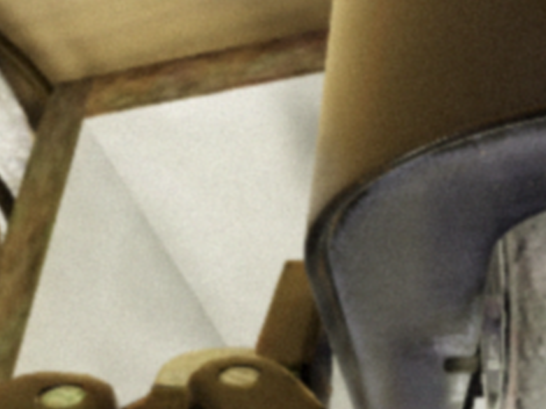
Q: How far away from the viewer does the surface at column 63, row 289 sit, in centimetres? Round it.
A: 25 centimetres
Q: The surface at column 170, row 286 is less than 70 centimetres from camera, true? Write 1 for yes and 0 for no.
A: 1
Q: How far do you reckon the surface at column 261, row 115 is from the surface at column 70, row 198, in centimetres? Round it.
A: 5 centimetres
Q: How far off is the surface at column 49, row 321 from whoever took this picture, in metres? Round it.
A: 0.24 metres
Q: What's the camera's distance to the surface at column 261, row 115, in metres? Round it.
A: 0.27 metres
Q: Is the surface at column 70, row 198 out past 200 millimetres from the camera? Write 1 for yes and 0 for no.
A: 1
